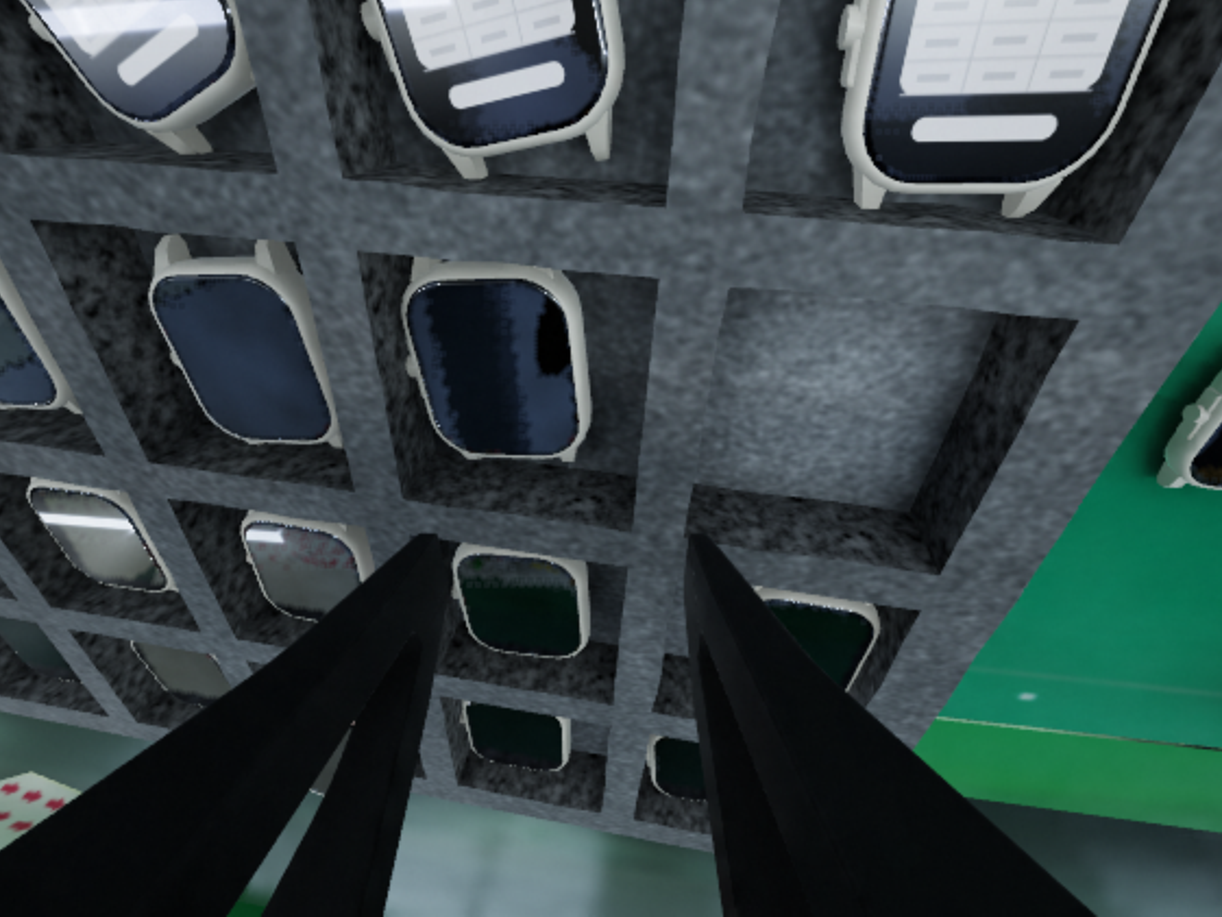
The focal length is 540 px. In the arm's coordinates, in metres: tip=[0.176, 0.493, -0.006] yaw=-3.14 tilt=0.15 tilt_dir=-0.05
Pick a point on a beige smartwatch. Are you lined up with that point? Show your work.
Beige smartwatch: pixel (489, 404)
Spot straight below the gripper: (604, 409)
Error right in the image: about -0.025 m
Error up in the image: about 0.007 m
Image right, in the arm's axes = (cos(yaw), sin(yaw)) = (cos(-3.14), sin(-3.14)) = (-1.000, -0.002)
Image up, in the arm's axes = (-sin(yaw), cos(yaw)) = (0.002, -1.000)
Move = error right * image right + error up * image up = -0.025 * (-1.000, -0.002) + 0.007 * (0.002, -1.000) = (0.025, -0.007) m
Goal = tip + move = (0.176, 0.493) + (0.025, -0.007) = (0.201, 0.486) m
Length of the move = sqrt(0.025^2 + (-0.007)^2) = 0.026 m
Lined up (within 0.02 m)? 0.026 >= 0.02, so no
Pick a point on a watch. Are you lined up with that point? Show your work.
Watch: pixel (480, 9)
Spot straight below the gripper: (604, 409)
Error right in the image: about -0.018 m
Error up in the image: about 0.080 m
Image right, in the arm's axes = (cos(yaw), sin(yaw)) = (cos(-3.14), sin(-3.14)) = (-1.000, -0.002)
Image up, in the arm's axes = (-sin(yaw), cos(yaw)) = (0.002, -1.000)
Move = error right * image right + error up * image up = -0.018 * (-1.000, -0.002) + 0.080 * (0.002, -1.000) = (0.018, -0.080) m
Goal = tip + move = (0.176, 0.493) + (0.018, -0.080) = (0.194, 0.413) m
Length of the move = sqrt(0.018^2 + (-0.080)^2) = 0.082 m
Lined up (within 0.02 m)? 0.082 >= 0.02, so no
